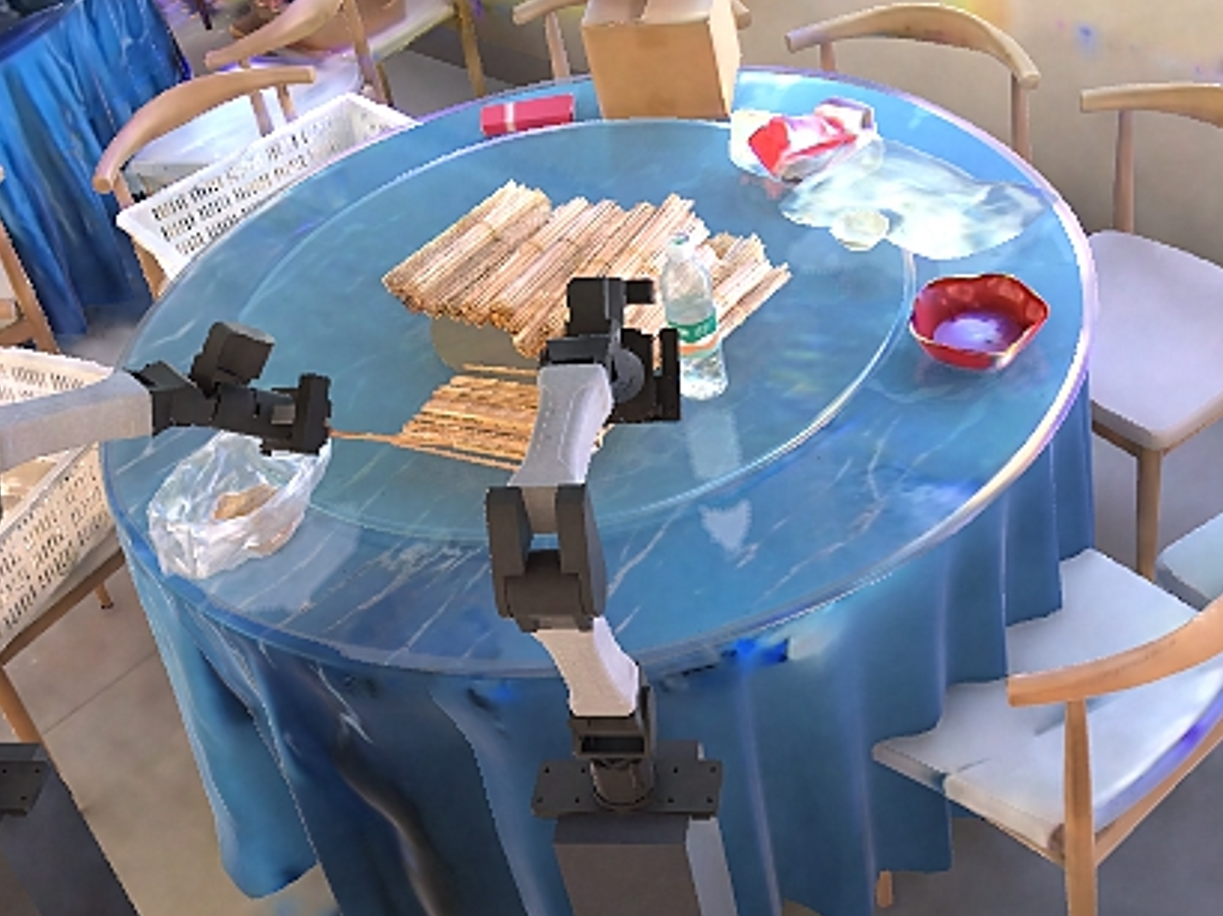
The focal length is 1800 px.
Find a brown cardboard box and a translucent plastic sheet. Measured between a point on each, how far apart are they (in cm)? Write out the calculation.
Brown cardboard box: pixel (681, 58), depth ≈ 284.4 cm
Translucent plastic sheet: pixel (857, 183), depth ≈ 263.0 cm
Offset in the image plane ≈ 34.2 cm
Depth offset = 284.4 − 263.0 = 21.4 cm
Straight-line distance = √(offset in the image plane² + depth offset²) = √(34.2² + 21.4²) = 40.3 cm
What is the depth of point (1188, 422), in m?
2.654
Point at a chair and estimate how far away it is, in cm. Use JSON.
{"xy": [1102, 726], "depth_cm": 225.9}
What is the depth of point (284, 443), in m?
2.111
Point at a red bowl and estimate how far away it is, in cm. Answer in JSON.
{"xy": [982, 341], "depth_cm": 236.0}
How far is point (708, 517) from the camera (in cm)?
219.6
